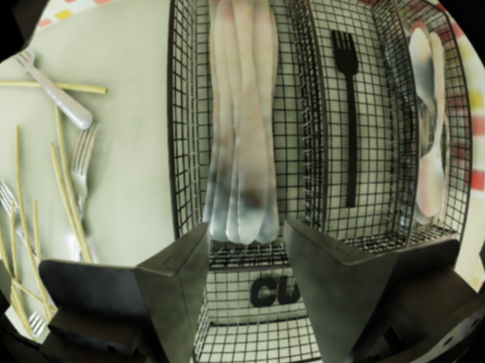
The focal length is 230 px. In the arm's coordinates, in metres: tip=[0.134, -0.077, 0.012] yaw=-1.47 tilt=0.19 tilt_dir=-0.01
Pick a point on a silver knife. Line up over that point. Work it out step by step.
Silver knife: pixel (228, 140)
Where the gripper would land: (241, 211)
Error right in the picture ≈ -0.007 m
Error up in the picture ≈ 0.048 m
Picture right, in the arm's axes = (cos(yaw), sin(yaw)) = (cos(-1.47), sin(-1.47)) = (0.101, -0.995)
Picture up, in the arm's axes = (-sin(yaw), cos(yaw)) = (0.995, 0.101)
Move = error right * picture right + error up * picture up = -0.007 * (0.101, -0.995) + 0.048 * (0.995, 0.101) = (0.047, 0.012) m
New position = tip + move = (0.134, -0.077) + (0.047, 0.012) = (0.181, -0.065) m
Distance to move = sqrt(0.047^2 + 0.012^2) = 0.049 m
Lined up before the move (within 0.02 m)? 0.049 >= 0.02, so no
